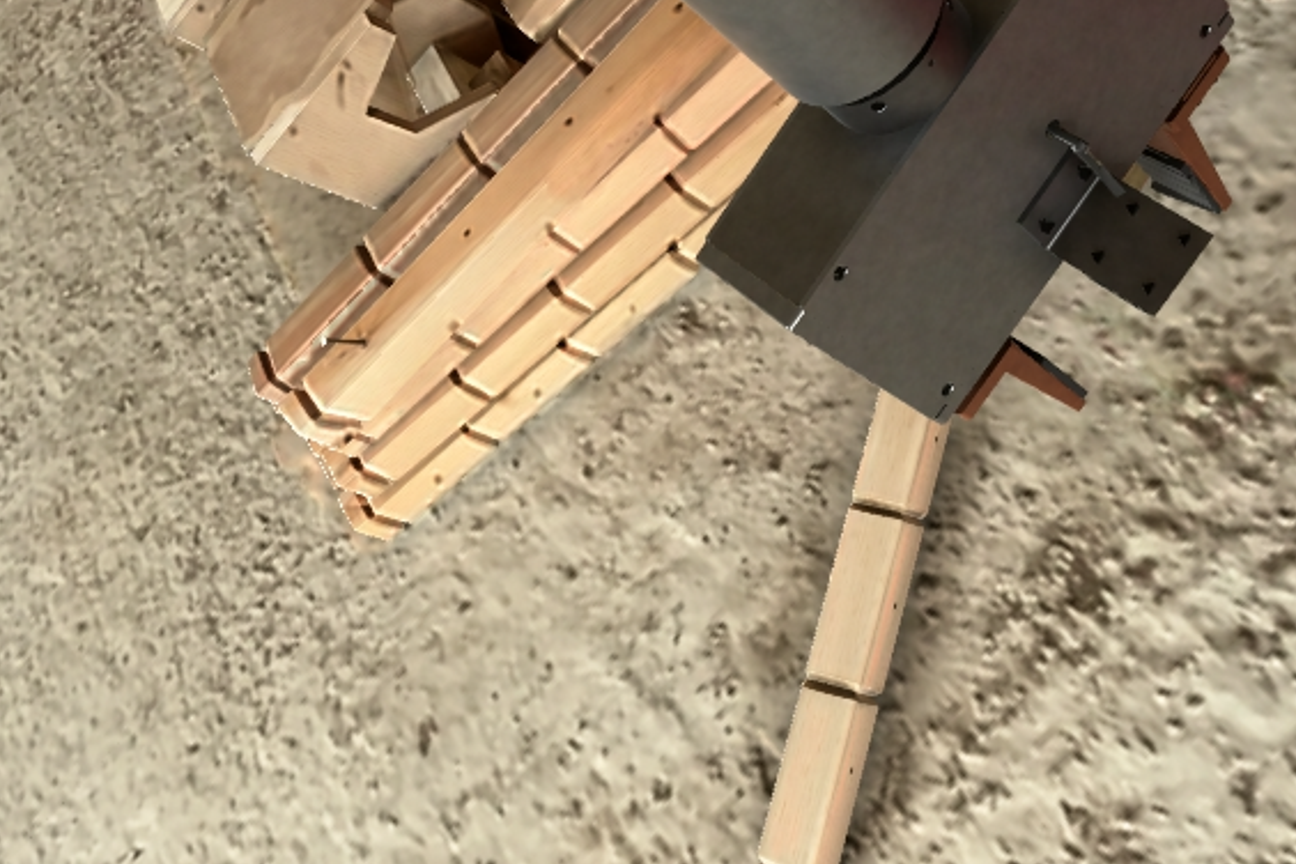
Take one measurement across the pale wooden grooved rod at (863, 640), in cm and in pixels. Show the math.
Actual size ≈ 3.3 cm
Opposite edges: (816, 629), (893, 648)
Size in pixels = √((893 - 816)² + (648 - 629)²) = 79 px
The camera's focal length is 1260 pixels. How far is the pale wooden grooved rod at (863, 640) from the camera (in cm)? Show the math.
Depth = focal length · actual size / size in pixels = 1260 · 3.3 / 79 = 52.6 cm
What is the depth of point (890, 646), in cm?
51.9
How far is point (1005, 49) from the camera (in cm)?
31.1
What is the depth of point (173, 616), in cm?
74.4
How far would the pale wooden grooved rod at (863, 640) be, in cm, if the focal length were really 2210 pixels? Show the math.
Depth = focal length · actual size / size in pixels = 2210 · 3.3 / 79 = 92.3 cm
